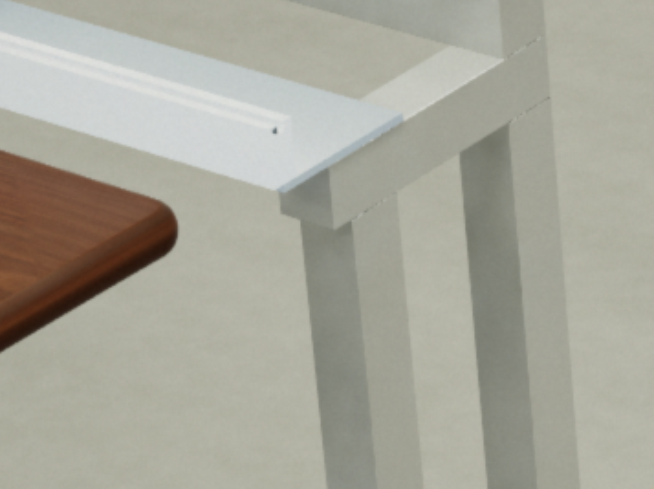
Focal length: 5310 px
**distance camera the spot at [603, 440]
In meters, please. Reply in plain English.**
4.02 meters.

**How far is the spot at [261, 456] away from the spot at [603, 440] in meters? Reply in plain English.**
Around 0.26 meters.

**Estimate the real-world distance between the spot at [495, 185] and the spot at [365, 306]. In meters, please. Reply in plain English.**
The distance is about 0.14 meters.

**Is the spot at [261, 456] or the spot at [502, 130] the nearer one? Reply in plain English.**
The closer one is the spot at [502, 130].

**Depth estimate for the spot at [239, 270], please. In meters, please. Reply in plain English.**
The camera is 4.33 meters from the spot at [239, 270].

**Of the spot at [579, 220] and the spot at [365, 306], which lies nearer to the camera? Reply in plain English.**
The spot at [365, 306] is nearer.

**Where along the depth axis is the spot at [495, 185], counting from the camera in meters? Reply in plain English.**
That's 3.06 meters.

